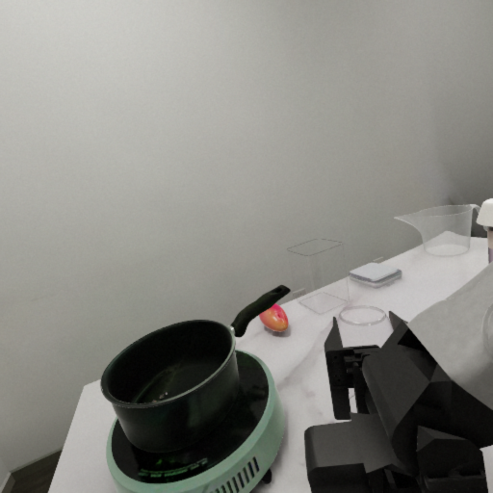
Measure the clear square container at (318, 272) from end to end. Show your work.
Physical size: about 21.4 cm
Opposite edges: (313, 239), (328, 312)
Size in pixels = sqrt((328 - 313)^2 + (312 - 239)^2) = 75 px
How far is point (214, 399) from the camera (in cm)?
34.5
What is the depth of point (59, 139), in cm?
114.1
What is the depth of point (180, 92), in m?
1.284
